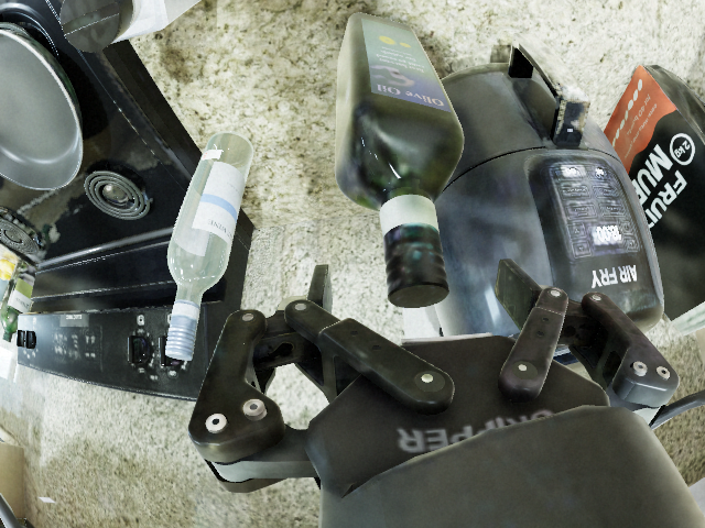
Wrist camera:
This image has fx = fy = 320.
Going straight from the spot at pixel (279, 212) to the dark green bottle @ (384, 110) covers 435 mm.
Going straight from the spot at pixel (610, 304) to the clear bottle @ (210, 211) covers 359 mm.
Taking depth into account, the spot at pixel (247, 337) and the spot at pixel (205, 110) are 395 mm apart.
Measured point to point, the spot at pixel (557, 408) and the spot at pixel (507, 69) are 362 mm apart.
